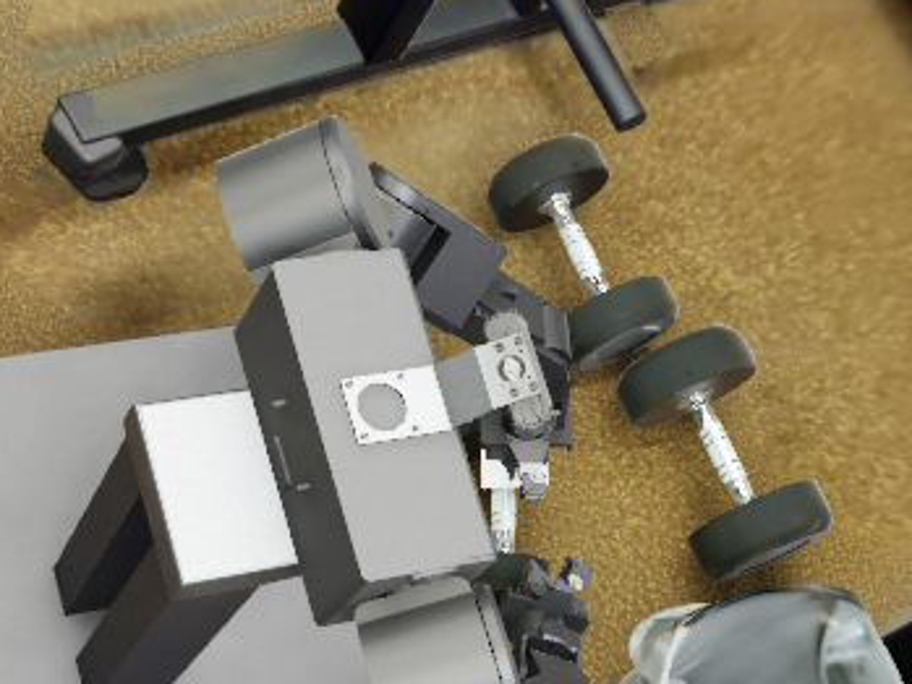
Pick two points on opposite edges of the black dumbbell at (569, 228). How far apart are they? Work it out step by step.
Physical size: about 28.2 cm
Edge pixels: (529, 149), (633, 352)
Size in the image = sqrt((633 - 529)^2 + (352 - 149)^2) = 228 px
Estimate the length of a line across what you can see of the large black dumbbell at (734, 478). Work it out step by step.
Physical size: about 29.5 cm
Edge pixels: (667, 342), (776, 561)
Size in the image = sqrt((776 - 667)^2 + (561 - 342)^2) = 245 px
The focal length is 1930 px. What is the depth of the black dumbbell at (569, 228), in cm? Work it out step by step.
Depth = focal length * physical size / size in the image = 1930 * 28.2 / 228 = 238.7 cm
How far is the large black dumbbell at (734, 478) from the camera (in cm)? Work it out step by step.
Depth = focal length * physical size / size in the image = 1930 * 29.5 / 245 = 232.4 cm
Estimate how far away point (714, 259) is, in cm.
254.4
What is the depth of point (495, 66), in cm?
255.4
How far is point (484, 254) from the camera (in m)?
1.920
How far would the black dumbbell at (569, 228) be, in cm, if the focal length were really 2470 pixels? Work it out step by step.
Depth = focal length * physical size / size in the image = 2470 * 28.2 / 228 = 305.5 cm
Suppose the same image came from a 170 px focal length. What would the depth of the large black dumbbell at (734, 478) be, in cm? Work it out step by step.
Depth = focal length * physical size / size in the image = 170 * 29.5 / 245 = 20.5 cm
